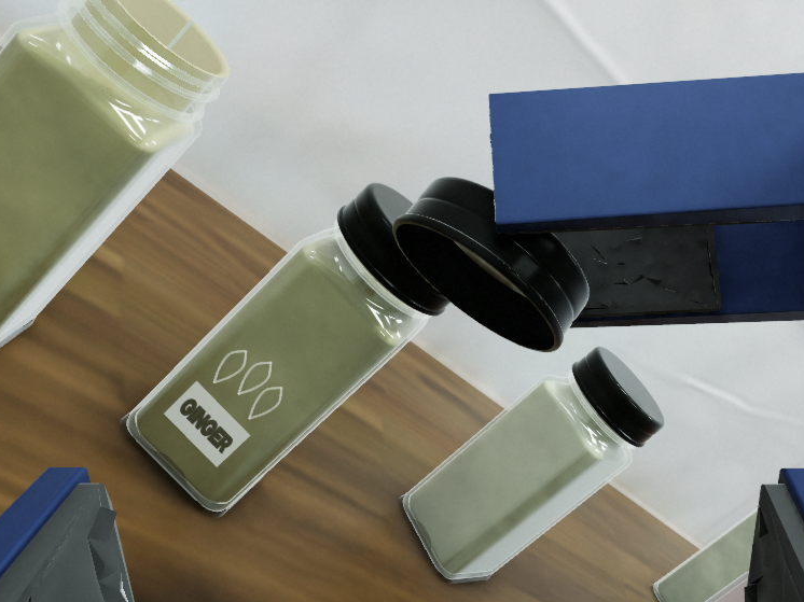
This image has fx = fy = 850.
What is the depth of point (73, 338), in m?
0.26
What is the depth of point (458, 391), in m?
0.48
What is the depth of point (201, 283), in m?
0.34
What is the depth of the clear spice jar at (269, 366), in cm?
23.8
